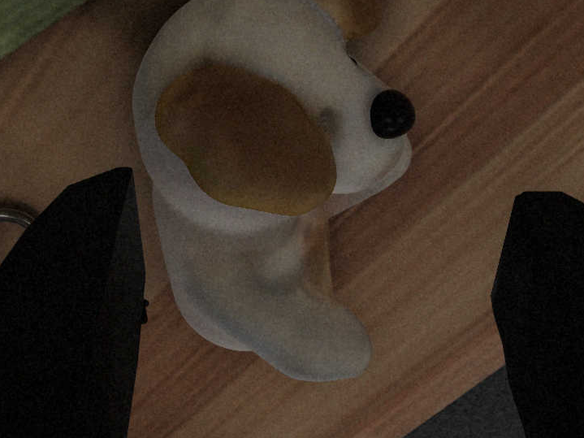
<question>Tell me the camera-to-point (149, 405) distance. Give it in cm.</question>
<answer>about 20.3 cm</answer>
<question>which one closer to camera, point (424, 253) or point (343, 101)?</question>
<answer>point (343, 101)</answer>
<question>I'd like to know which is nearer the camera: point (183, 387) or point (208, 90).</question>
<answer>point (208, 90)</answer>
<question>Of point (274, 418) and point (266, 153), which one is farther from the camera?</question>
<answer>point (274, 418)</answer>
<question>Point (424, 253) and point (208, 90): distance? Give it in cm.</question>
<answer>about 8.1 cm</answer>
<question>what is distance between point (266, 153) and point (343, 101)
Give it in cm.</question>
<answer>about 2.0 cm</answer>
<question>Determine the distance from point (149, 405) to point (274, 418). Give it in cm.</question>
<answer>about 3.1 cm</answer>
